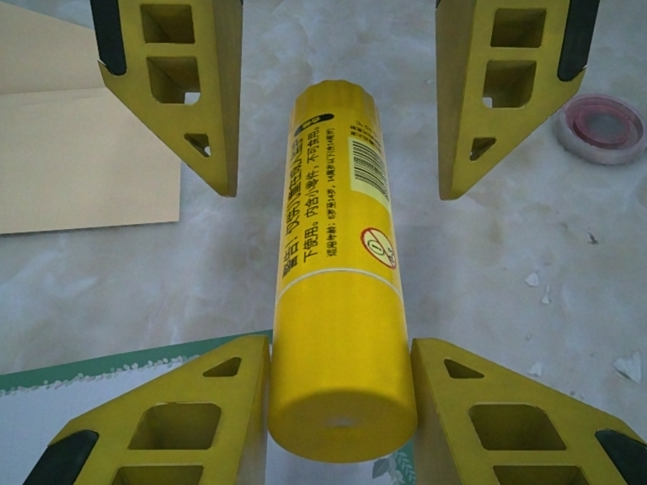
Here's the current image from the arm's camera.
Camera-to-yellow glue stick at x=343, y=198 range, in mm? 124 mm
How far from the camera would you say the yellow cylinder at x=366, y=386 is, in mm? 92 mm
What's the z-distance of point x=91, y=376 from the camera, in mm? 265 mm
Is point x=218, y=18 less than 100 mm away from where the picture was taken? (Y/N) N
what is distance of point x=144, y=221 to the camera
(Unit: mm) 313 mm
